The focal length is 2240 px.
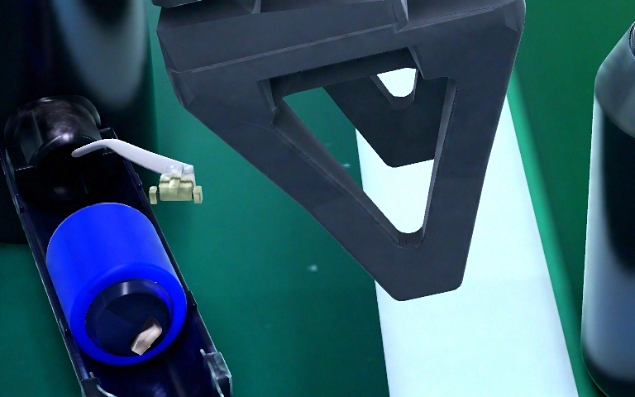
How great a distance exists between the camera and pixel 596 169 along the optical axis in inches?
22.69

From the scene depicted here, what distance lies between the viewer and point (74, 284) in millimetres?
564

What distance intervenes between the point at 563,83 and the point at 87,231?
228 millimetres

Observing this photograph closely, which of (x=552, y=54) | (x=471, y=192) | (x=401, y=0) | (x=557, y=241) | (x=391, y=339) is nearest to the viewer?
(x=401, y=0)

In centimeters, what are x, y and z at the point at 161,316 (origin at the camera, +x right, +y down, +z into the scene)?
(-3.9, 3.0, 56.5)

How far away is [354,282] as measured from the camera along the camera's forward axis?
646 millimetres

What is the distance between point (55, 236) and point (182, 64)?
178 mm

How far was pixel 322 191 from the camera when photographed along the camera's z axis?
44.3 centimetres

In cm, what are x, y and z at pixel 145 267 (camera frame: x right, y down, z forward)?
(-4.3, 1.7, 56.1)

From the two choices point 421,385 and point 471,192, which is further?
point 421,385

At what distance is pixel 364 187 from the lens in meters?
0.69

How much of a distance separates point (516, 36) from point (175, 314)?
0.605ft

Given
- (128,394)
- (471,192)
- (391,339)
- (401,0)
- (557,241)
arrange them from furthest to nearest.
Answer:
1. (557,241)
2. (391,339)
3. (128,394)
4. (471,192)
5. (401,0)

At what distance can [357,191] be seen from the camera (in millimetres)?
450

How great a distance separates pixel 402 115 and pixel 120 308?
0.327 feet

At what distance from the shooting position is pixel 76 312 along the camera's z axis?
56.1 cm

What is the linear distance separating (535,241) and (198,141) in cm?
12.0

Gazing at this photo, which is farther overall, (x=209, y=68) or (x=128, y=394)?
(x=128, y=394)

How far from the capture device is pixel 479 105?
0.43m

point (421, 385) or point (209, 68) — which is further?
point (421, 385)

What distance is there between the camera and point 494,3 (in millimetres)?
409

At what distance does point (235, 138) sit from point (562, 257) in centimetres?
25.1

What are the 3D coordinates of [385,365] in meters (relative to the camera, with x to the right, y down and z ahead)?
(0.019, 0.046, 0.611)
